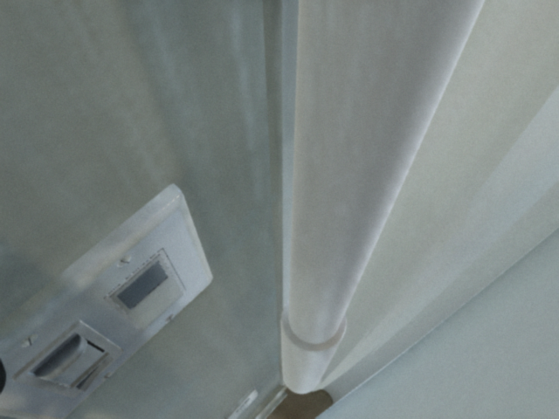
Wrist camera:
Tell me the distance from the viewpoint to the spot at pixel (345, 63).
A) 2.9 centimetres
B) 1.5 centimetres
A)
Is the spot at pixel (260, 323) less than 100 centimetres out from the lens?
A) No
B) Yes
B)
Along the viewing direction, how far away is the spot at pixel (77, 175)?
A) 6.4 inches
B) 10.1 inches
A)
